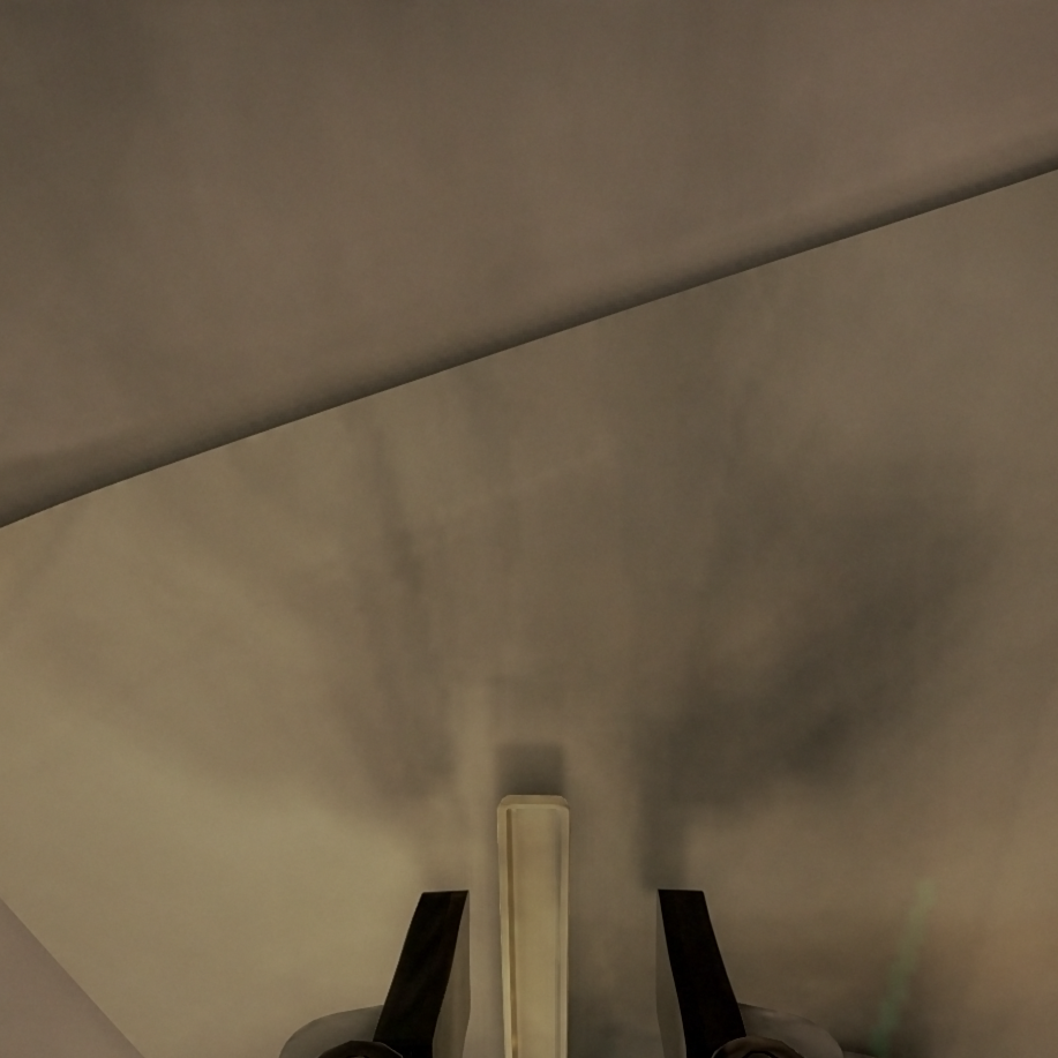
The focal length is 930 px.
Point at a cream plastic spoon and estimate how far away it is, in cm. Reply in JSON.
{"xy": [523, 848], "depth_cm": 14.5}
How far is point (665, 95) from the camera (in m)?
0.104
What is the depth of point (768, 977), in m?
0.174
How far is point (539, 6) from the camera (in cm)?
10.0
